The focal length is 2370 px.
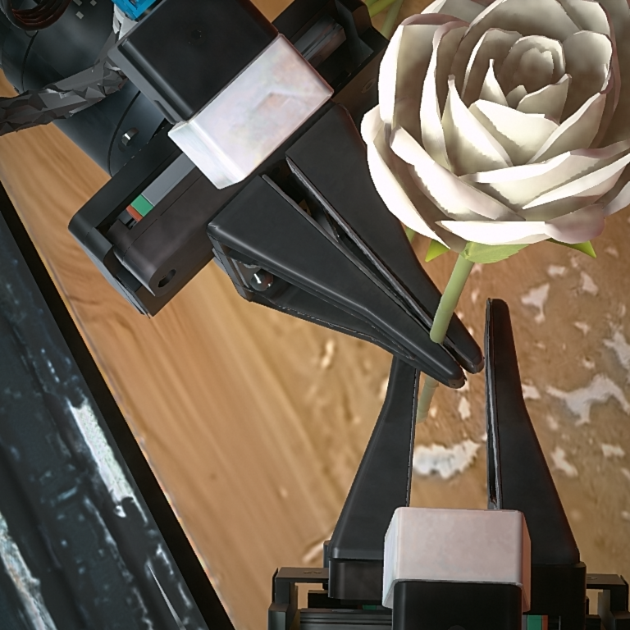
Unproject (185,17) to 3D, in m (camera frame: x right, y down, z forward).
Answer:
(-0.031, -0.071, 0.568)

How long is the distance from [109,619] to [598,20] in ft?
2.097

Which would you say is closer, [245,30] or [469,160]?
[469,160]

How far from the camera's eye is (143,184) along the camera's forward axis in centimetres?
64.7

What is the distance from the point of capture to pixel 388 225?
644mm

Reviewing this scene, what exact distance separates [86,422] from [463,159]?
0.624m

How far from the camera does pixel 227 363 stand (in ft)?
3.479

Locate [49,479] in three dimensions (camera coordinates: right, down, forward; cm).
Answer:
(-11.8, 7.3, 105.6)

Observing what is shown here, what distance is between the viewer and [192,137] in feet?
1.892

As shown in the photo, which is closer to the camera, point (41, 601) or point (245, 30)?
point (245, 30)

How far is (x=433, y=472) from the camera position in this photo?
3.445 ft

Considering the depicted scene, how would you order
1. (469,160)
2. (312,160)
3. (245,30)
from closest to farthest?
(469,160), (245,30), (312,160)

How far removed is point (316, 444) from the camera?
1.053 m

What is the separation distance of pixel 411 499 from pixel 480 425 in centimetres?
4.5

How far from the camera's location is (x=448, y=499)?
1.048 metres

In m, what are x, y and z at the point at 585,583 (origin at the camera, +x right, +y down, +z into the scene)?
(0.075, 0.075, 0.659)

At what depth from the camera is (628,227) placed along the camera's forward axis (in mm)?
1065

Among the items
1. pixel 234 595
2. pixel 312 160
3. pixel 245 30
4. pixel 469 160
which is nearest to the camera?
pixel 469 160

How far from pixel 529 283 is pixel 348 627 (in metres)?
0.419

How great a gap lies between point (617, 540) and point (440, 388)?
0.102 metres

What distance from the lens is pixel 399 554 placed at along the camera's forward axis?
589 mm

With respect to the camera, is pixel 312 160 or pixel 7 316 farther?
pixel 7 316

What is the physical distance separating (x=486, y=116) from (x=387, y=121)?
2.4 centimetres
